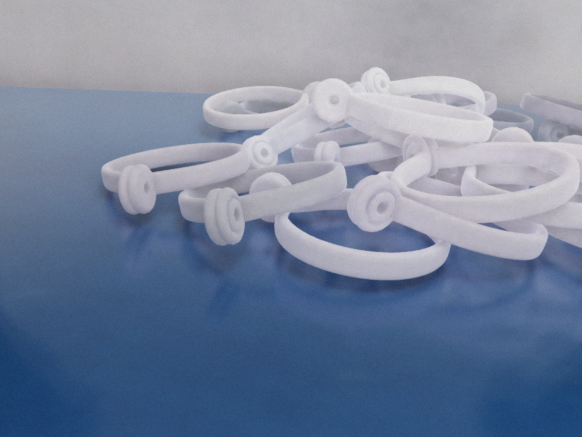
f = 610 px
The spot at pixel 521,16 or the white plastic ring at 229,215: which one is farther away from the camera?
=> The spot at pixel 521,16.
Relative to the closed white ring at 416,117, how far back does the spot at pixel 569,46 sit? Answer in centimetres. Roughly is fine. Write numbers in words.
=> Seventeen centimetres.
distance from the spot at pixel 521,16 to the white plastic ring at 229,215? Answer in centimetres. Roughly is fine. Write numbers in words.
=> Twenty-six centimetres.
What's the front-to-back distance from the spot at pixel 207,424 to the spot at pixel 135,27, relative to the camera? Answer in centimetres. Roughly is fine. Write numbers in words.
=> Twenty-four centimetres.
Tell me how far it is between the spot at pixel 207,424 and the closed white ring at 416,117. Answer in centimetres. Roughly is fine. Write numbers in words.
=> Eleven centimetres.
